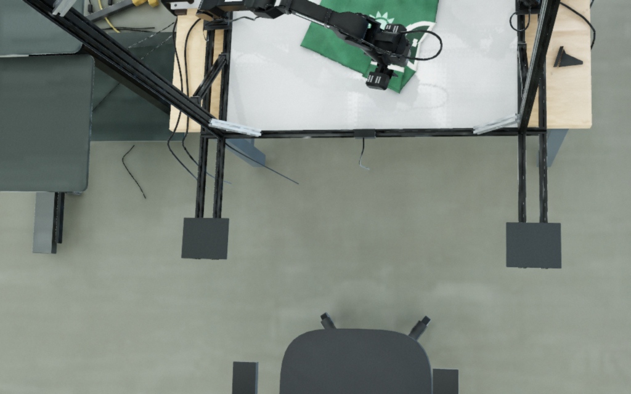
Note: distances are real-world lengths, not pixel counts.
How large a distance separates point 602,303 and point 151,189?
5.946ft

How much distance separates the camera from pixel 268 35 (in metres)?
2.232

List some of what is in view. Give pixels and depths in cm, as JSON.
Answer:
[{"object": "small dark bracket", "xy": [564, 61], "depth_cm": 203.0}]

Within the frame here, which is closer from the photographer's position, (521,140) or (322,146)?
(521,140)

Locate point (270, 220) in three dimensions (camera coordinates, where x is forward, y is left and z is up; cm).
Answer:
(294.0, 18.1, -9.5)

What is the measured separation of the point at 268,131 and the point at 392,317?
98.8 cm

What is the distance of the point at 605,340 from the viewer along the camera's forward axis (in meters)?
2.607

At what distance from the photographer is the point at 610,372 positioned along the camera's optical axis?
8.488 feet

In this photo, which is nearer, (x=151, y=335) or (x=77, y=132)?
(x=77, y=132)

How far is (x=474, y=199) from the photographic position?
2.783 meters

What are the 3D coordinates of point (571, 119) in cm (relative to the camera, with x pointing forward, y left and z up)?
(200.5, -69.6, 21.2)

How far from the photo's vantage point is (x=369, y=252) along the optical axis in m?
2.835

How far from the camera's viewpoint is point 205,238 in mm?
2146

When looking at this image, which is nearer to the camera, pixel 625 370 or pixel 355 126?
pixel 355 126

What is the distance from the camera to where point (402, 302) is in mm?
2778

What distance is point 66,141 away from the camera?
217.7 cm

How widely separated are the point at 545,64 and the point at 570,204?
2.767 feet

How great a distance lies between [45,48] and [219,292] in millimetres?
1191
